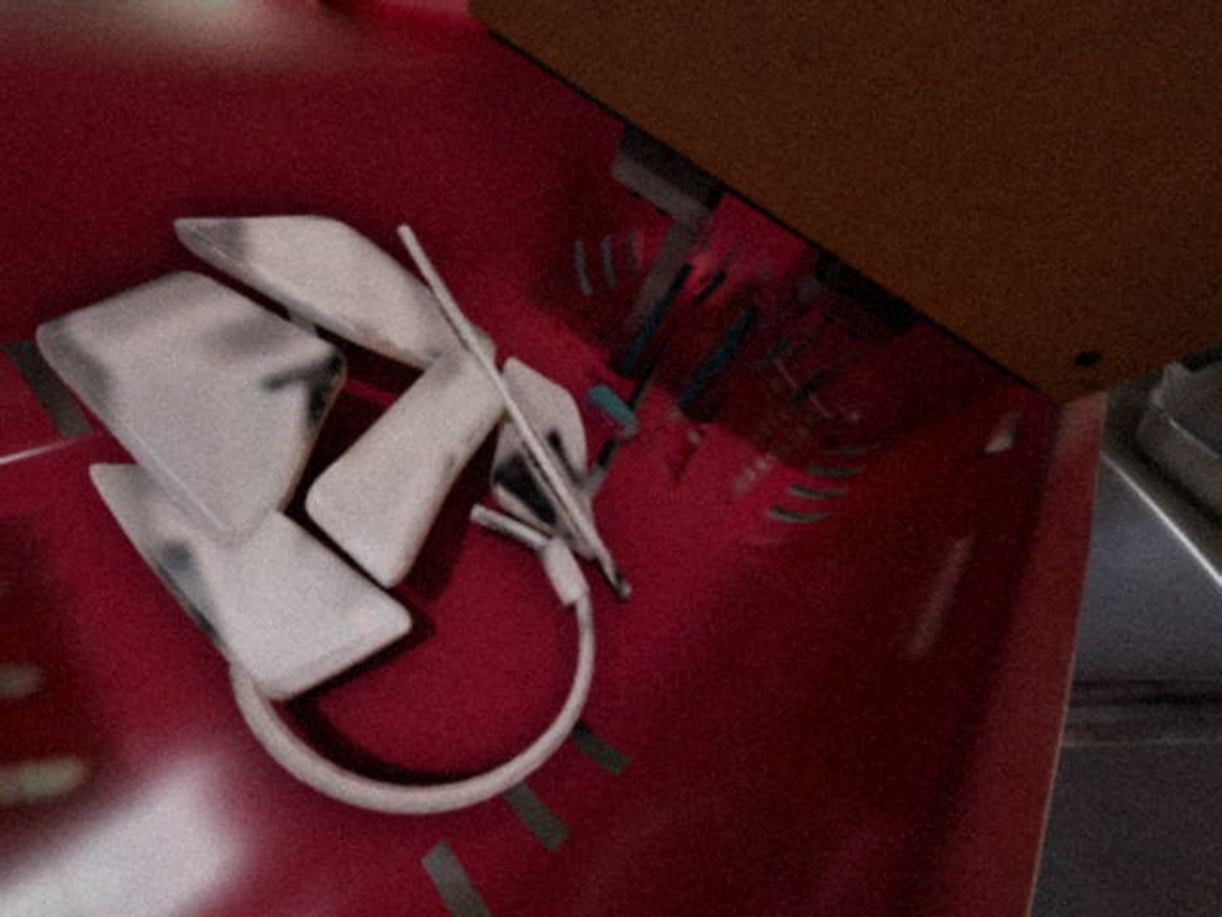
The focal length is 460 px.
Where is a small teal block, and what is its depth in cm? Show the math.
Location: (619, 426)
Opposite edges: (591, 389), (631, 440)
Size in the image = sqrt((631 - 591)**2 + (440 - 389)**2) = 65 px
Real size ~ 2.2 cm
Distance = focal length * real size / size in the image = 460 * 2.2 / 65 = 15.6 cm
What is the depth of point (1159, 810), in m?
0.153
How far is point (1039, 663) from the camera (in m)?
0.068
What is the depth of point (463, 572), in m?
0.117
